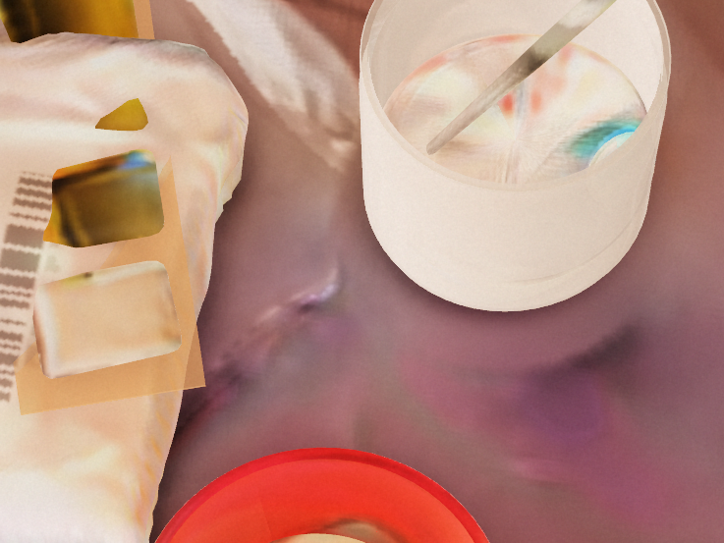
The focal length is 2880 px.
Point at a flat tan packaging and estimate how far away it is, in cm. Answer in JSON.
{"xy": [136, 324], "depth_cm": 85.0}
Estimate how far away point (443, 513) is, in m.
0.827
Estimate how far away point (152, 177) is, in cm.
87.6
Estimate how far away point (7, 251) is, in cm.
86.0
